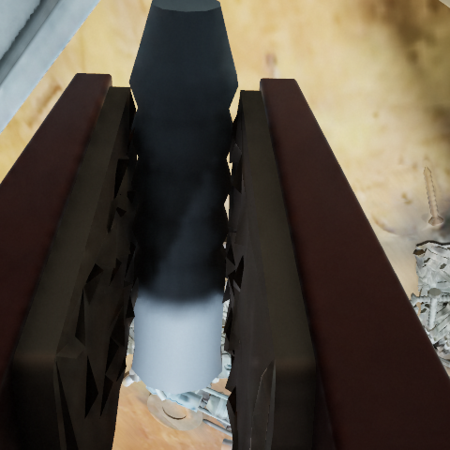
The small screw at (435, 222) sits 0.228 m from the gripper's fingertips.
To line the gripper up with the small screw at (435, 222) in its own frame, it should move 0.098 m right and 0.110 m down.
